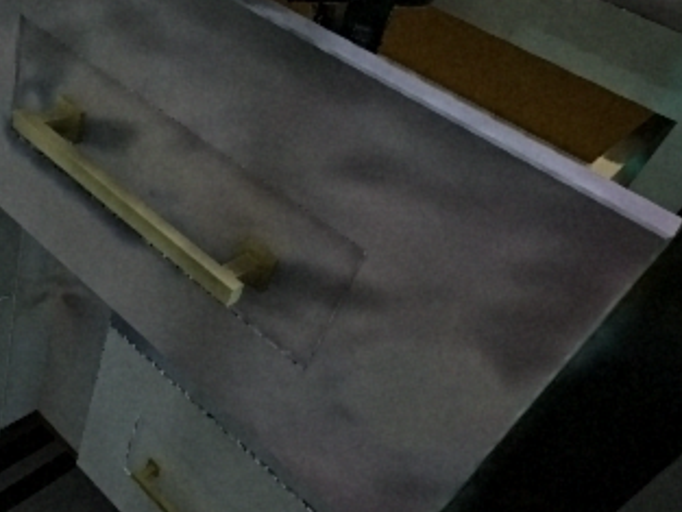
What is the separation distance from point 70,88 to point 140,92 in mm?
56

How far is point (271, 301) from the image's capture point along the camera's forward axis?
297 millimetres

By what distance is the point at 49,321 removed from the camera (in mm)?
821

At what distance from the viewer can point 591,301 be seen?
0.737 feet

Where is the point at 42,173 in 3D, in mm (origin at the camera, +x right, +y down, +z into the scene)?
(-167, -47, 352)

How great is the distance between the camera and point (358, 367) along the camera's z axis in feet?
0.92

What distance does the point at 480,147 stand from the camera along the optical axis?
226 mm

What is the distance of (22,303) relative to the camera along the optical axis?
75.6cm

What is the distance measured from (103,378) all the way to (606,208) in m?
0.68

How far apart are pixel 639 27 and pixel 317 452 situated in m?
0.29

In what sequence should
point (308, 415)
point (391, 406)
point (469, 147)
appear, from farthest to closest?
point (308, 415)
point (391, 406)
point (469, 147)

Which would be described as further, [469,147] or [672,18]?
[672,18]

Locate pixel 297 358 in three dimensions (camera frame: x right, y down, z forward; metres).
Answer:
(-0.021, 0.046, 0.299)

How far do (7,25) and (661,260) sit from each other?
0.39 m

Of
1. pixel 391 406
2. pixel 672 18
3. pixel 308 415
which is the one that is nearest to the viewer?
pixel 391 406

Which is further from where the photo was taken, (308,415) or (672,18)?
(672,18)

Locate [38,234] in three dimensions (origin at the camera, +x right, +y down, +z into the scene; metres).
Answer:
(-0.180, -0.013, 0.372)

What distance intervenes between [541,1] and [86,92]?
27.5cm

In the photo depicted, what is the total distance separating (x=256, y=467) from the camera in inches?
26.30

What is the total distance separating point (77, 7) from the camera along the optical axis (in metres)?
0.30

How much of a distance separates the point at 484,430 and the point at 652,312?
8.97 inches

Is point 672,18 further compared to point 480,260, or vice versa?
point 672,18

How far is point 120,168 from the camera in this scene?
1.057 feet
